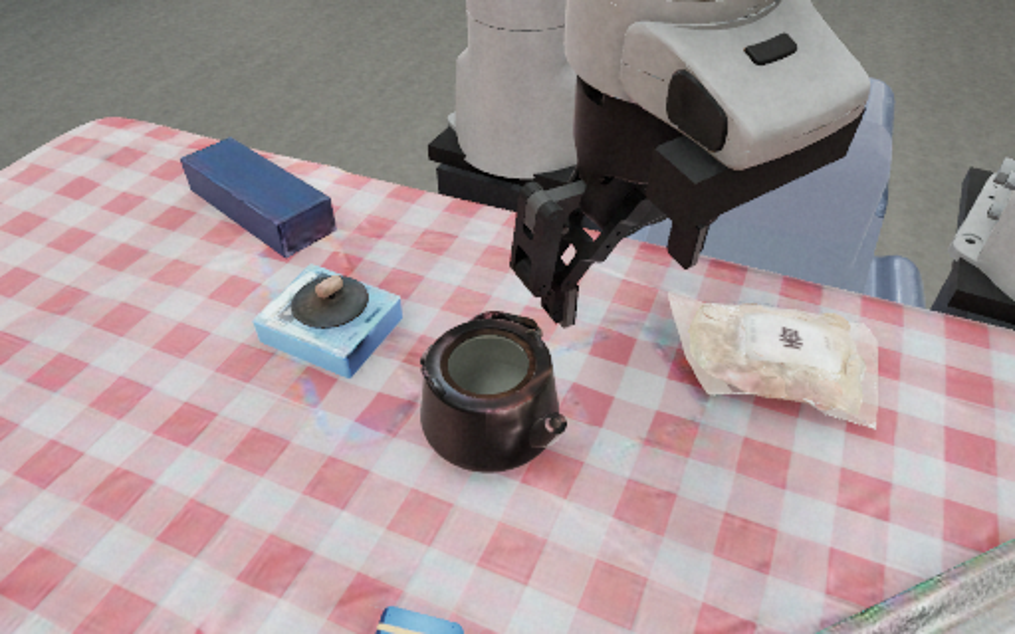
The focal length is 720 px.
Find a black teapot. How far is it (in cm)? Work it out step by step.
Pixel: (486, 419)
Opposite edges: (469, 321), (504, 471)
Span in pixels = √((504 - 469)² + (471 - 321)²) = 154 px
Actual span ≈ 10.2 cm
Depth = focal length × actual span / span in pixels = 720 × 10.2 / 154 = 47.7 cm
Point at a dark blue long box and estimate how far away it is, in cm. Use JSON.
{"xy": [286, 244], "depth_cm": 63.1}
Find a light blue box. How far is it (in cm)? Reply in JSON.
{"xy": [377, 316], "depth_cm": 54.9}
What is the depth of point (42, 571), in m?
0.429
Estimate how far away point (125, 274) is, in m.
0.626
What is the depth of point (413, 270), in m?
0.625
